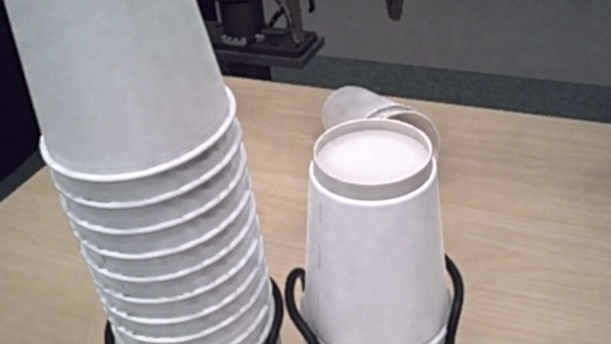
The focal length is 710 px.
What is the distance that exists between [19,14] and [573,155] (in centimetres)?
59.6

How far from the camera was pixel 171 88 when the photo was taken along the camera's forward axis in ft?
0.917

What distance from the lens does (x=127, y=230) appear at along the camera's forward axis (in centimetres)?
30.3

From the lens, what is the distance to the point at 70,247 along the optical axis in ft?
2.186

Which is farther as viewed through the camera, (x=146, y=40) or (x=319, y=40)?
(x=319, y=40)

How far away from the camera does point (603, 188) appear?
0.670m

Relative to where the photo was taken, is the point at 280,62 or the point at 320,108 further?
the point at 280,62

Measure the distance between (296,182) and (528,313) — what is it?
0.271m

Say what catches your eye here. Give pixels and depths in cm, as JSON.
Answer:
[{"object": "dark brown double cup holder", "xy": [291, 311], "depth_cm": 39.2}]

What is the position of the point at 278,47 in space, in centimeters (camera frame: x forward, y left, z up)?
(97.1, 3.7, 17.1)

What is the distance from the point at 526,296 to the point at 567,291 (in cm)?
3.3

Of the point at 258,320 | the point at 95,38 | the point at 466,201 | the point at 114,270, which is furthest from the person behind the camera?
the point at 466,201

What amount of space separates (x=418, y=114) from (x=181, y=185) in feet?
1.278

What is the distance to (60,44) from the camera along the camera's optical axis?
261mm

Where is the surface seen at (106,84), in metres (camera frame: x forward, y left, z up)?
(0.268, 0.075, 0.033)

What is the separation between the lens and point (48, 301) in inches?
23.93

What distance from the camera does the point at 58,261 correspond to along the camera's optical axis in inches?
25.61

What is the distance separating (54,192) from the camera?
29.34 inches
